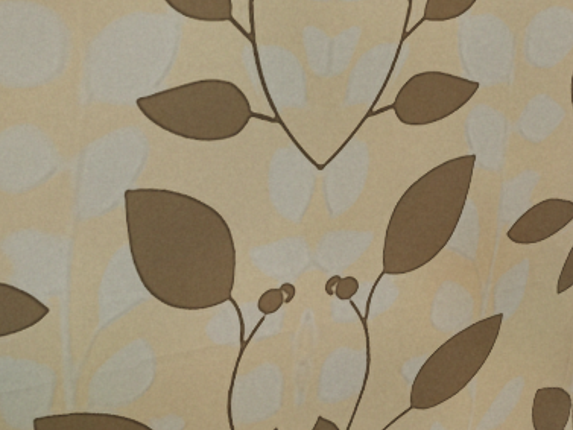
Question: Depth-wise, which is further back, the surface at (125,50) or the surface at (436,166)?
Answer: the surface at (436,166)

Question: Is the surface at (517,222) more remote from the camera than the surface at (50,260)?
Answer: yep

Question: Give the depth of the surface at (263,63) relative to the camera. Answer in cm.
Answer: approximately 81.5 cm

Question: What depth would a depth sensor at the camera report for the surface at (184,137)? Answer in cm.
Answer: approximately 79.7 cm

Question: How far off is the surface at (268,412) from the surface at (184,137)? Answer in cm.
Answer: approximately 31.8 cm

